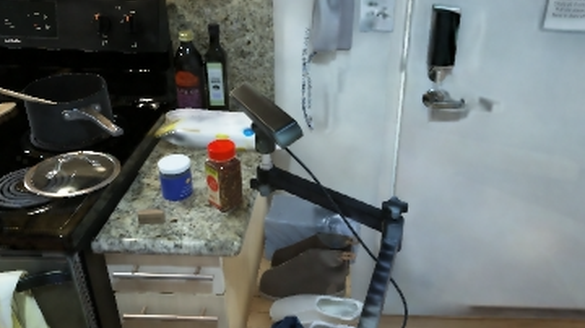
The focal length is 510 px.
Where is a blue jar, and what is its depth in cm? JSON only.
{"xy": [176, 182], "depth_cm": 109.0}
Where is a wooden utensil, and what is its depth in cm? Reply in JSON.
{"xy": [2, 111], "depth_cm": 130.9}
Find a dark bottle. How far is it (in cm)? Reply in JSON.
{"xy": [220, 72], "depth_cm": 139.7}
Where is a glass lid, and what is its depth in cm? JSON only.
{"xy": [106, 168], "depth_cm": 108.0}
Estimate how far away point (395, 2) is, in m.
1.407
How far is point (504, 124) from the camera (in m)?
1.575
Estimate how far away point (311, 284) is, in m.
1.364
